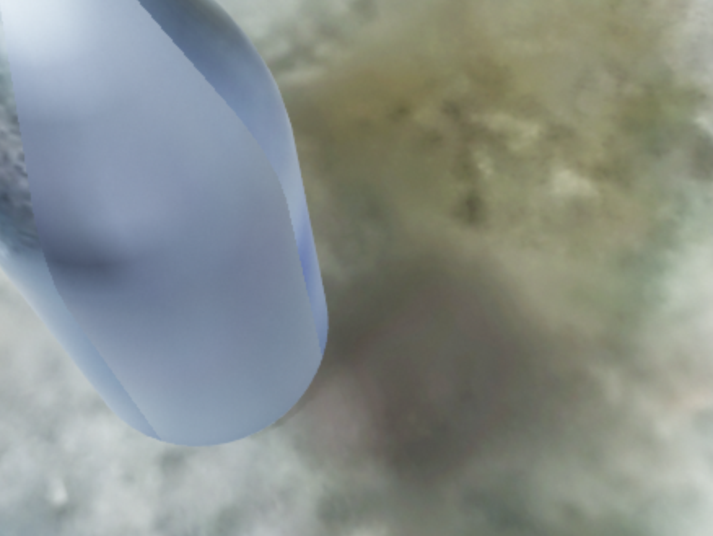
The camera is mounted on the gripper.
What's the camera's distance to point (20, 31)? Use centimeters.
16.1
does the camera sit more than 40 centimetres from point (196, 316)
(yes/no)
no
From this vantage point, how far off is point (201, 359)? Use centimeters.
23.2
Are the camera and point (67, 59) separated by more than 9 centimetres? (yes/no)
yes
In this picture, how far from the camera is point (173, 87)? Use centimeters.
17.7
Distance of point (134, 261) from the lens? Use centimeters.
19.3
Give me the range from the camera to point (38, 220). Use centimeters.
18.6
